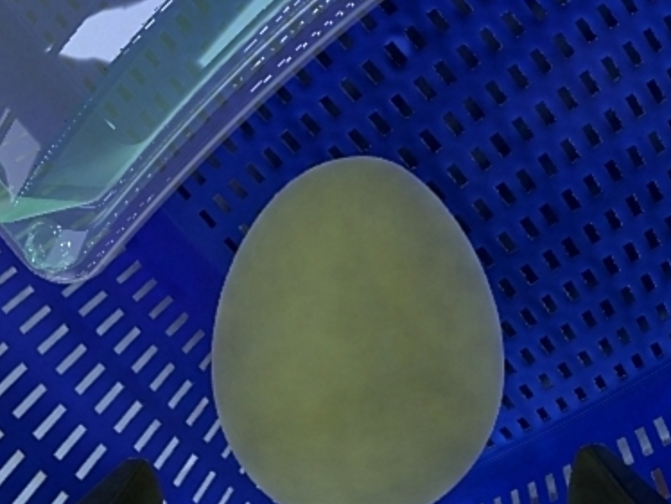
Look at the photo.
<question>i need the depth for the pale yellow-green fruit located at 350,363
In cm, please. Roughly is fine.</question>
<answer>9</answer>
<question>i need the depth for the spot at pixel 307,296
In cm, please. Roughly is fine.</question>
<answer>9</answer>
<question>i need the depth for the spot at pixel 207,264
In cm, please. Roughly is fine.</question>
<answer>17</answer>
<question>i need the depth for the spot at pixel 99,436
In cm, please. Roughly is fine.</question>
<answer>12</answer>
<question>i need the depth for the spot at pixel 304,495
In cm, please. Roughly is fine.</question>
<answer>10</answer>
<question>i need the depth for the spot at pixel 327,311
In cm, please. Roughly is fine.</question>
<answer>9</answer>
